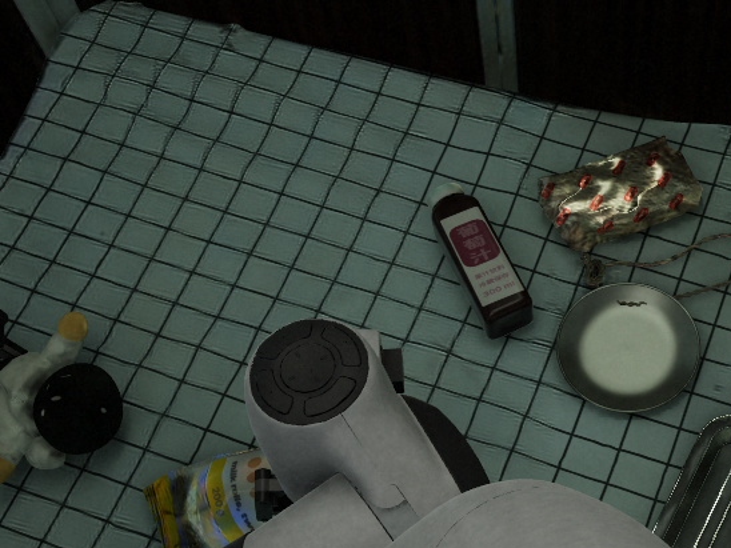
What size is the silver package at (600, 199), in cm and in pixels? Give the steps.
Real size ≈ 14.5 cm
Edge pixels: (549, 219), (688, 166)
Size in pixels = sqrt((688 - 549)^2 + (219 - 166)^2) = 149 px
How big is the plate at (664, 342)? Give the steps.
Real size ≈ 13.4 cm
Edge pixels: (556, 348), (700, 348)
Size in pixels = 700 - 556 = 144 px
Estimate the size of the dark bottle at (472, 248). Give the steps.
Real size ≈ 14.6 cm
Edge pixels: (446, 197), (515, 330)
Size in pixels = sqrt((515 - 446)^2 + (330 - 197)^2) = 150 px
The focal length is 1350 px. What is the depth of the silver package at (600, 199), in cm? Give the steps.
Distance = focal length * real size / size in pixels = 1350 * 14.5 / 149 = 131.4 cm
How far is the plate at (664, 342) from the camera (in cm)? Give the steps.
Distance = focal length * real size / size in pixels = 1350 * 13.4 / 144 = 125.6 cm
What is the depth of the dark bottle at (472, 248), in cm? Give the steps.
Distance = focal length * real size / size in pixels = 1350 * 14.6 / 150 = 131.4 cm
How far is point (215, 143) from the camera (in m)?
1.398
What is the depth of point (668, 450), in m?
1.228
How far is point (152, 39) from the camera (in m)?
1.460
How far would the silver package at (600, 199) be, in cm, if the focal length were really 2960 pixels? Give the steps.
Distance = focal length * real size / size in pixels = 2960 * 14.5 / 149 = 288.1 cm
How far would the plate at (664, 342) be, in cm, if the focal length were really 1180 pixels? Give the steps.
Distance = focal length * real size / size in pixels = 1180 * 13.4 / 144 = 109.8 cm
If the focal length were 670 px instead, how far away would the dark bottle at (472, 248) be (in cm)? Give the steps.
Distance = focal length * real size / size in pixels = 670 * 14.6 / 150 = 65.2 cm
